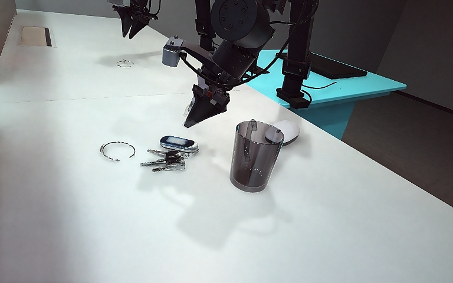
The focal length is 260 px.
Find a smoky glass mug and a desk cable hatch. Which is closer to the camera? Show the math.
Smoky glass mug: at (256, 149), depth ≈ 37.0 cm
Desk cable hatch: at (30, 36), depth ≈ 104.0 cm
Compare the depths: 37.0 < 104.0
Answer: smoky glass mug
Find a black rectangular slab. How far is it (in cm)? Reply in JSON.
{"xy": [337, 72], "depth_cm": 116.0}
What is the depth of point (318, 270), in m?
0.313
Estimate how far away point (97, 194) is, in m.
0.363
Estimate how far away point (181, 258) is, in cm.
29.9
